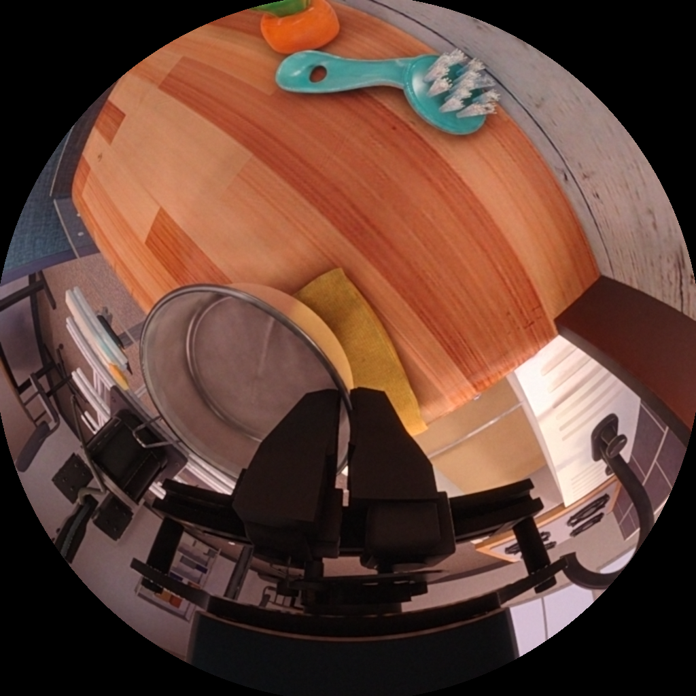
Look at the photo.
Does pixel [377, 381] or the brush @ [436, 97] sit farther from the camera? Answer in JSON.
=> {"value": "pixel [377, 381]"}
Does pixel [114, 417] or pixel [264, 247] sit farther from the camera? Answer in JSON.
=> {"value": "pixel [114, 417]"}
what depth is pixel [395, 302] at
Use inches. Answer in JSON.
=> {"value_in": 4.4}
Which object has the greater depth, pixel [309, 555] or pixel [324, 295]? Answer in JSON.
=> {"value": "pixel [324, 295]"}
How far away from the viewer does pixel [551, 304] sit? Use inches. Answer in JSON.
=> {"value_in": 3.8}
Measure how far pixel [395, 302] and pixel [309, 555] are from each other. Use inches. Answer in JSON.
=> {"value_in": 4.1}
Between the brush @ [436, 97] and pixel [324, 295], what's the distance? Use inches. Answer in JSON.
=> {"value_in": 3.9}
